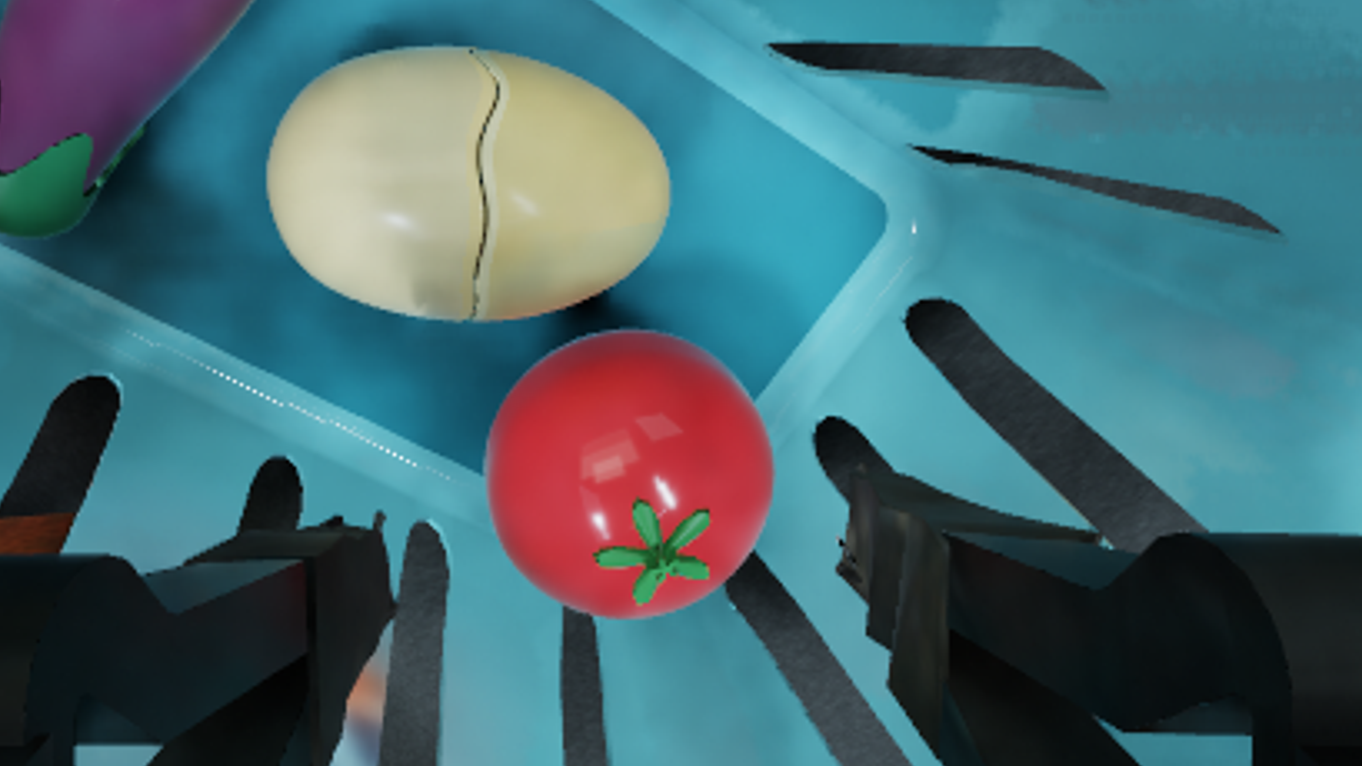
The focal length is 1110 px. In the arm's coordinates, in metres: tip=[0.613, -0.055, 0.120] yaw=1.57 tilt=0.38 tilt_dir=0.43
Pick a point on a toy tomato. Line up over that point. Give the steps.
Toy tomato: at (584, 501)
Where the gripper would land: (572, 412)
Error right in the image ≈ 0.001 m
Error up in the image ≈ -0.011 m
Image right, in the arm's axes = (cos(yaw), sin(yaw)) = (cos(1.57), sin(1.57)) = (0.001, 1.000)
Image up, in the arm's axes = (-sin(yaw), cos(yaw)) = (-1.000, 0.001)
Move = error right × image right + error up × image up = 0.001 × (0.001, 1.000) + (-0.011) × (-1.000, 0.001) = (0.011, 0.001) m
Target = tip + move = (0.613, -0.055) + (0.011, 0.001) = (0.624, -0.054) m
Distance to move = √(0.011² + 0.001²) = 0.011 m
Lined up before the move (within 0.02 m)? 0.011 < 0.02, so yes
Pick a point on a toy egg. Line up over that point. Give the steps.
Toy egg: at (604, 188)
Where the gripper would land: (572, 412)
Error right in the image ≈ 0.004 m
Error up in the image ≈ 0.040 m
Image right, in the arm's axes = (cos(yaw), sin(yaw)) = (cos(1.57), sin(1.57)) = (0.001, 1.000)
Image up, in the arm's axes = (-sin(yaw), cos(yaw)) = (-1.000, 0.001)
Move = error right × image right + error up × image up = 0.004 × (0.001, 1.000) + 0.040 × (-1.000, 0.001) = (-0.040, 0.004) m
Target = tip + move = (0.613, -0.055) + (-0.040, 0.004) = (0.573, -0.051) m
Distance to move = √((-0.040)² + 0.004²) = 0.040 m
Lined up before the move (within 0.02 m)? 0.040 ≥ 0.02, so no
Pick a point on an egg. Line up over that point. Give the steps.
Egg: at (404, 241)
Where the gripper would land: (572, 412)
Error right in the image ≈ -0.025 m
Error up in the image ≈ 0.035 m
Image right, in the arm's axes = (cos(yaw), sin(yaw)) = (cos(1.57), sin(1.57)) = (0.001, 1.000)
Image up, in the arm's axes = (-sin(yaw), cos(yaw)) = (-1.000, 0.001)
Move = error right × image right + error up × image up = -0.025 × (0.001, 1.000) + 0.035 × (-1.000, 0.001) = (-0.035, -0.025) m
Target = tip + move = (0.613, -0.055) + (-0.035, -0.025) = (0.578, -0.080) m
Distance to move = √((-0.035)² + (-0.025)²) = 0.043 m
Lined up before the move (within 0.02 m)? 0.043 ≥ 0.02, so no
